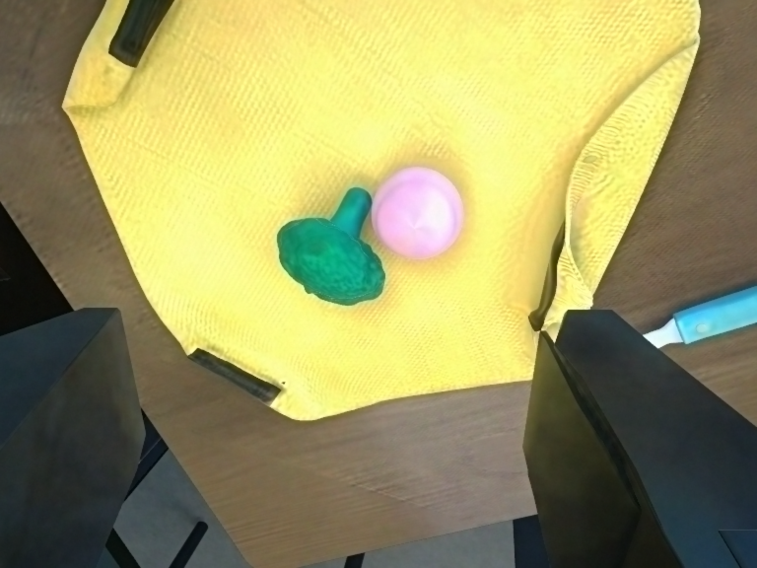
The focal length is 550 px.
**Up or down from the gripper's aim in the wrist cam: how far to the spot at pixel x=69, y=48? Tell me briefly.**
Estimate: 1.1cm up.

**To center the gripper on the pink ball, go left or right? Tell me briefly.**
I'm going with right.

**What advance is still needed to bring the fingertips level with the spot at pixel x=69, y=48? Tell me briefly.**
Around 23.8cm forward.

**Estimate how far the green toy broccoli sits to the left or right of the gripper tips. Tell me briefly.**
It's 2.2cm left.

